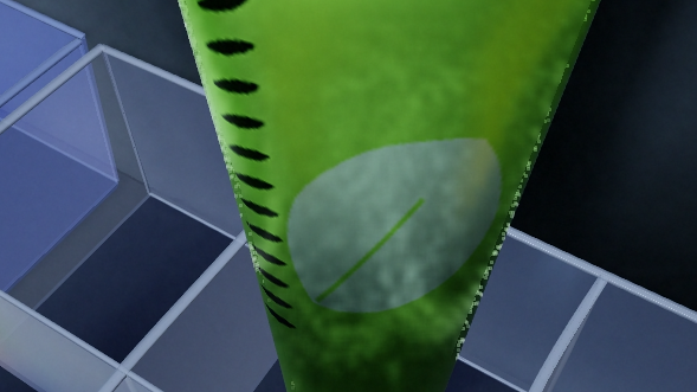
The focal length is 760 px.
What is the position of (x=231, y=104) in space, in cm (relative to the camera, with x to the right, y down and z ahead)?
(-1.3, -1.0, 8.5)

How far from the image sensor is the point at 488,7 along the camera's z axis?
70 mm

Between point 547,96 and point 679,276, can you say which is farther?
point 679,276

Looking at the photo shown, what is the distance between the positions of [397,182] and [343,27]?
0.020 metres

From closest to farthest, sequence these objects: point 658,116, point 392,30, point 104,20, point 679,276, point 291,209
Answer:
1. point 392,30
2. point 291,209
3. point 658,116
4. point 679,276
5. point 104,20

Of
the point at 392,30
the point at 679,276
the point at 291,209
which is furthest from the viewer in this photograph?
the point at 679,276

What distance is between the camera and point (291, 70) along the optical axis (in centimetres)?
7.8

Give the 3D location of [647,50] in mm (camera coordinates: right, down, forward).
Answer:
(43, -21, 108)

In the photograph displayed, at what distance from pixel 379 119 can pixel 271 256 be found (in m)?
0.032

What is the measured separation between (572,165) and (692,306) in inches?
1.43

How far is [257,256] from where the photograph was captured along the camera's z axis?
0.108 m

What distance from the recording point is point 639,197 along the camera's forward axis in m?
0.128

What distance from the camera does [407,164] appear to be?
0.275 feet

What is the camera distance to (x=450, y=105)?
7.7 centimetres

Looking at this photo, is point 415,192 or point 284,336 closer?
point 415,192

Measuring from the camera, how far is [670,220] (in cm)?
12.8

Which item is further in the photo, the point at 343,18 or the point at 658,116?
the point at 658,116

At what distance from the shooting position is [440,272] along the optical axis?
9.8cm

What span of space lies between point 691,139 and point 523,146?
45mm

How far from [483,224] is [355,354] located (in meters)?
0.032

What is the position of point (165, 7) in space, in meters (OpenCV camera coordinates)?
(-0.039, -0.040, 0.164)

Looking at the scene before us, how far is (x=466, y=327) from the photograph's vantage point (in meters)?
0.117
